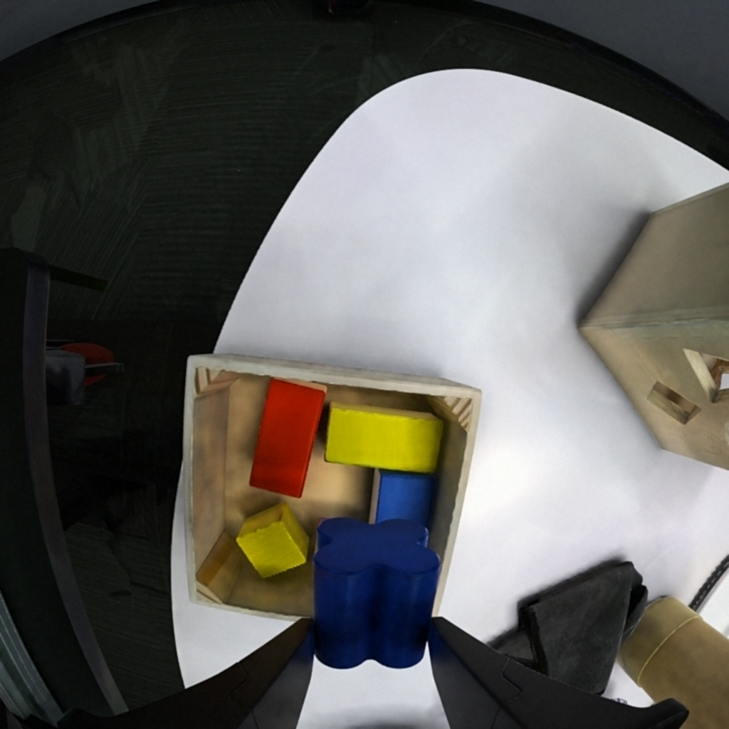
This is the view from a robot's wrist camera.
[request] Given the red rectangular block at pixel (289, 454) and pixel (361, 497), return the one farther from the camera.
[reply] pixel (361, 497)
[request] Given the blue clover block at pixel (391, 599) and the yellow cube at pixel (261, 542), return the one farther from the camera.
[reply] yellow cube
[request] Given the yellow rectangular block at pixel (353, 441) and pixel (589, 226), return the one farther from the camera.
[reply] pixel (589, 226)
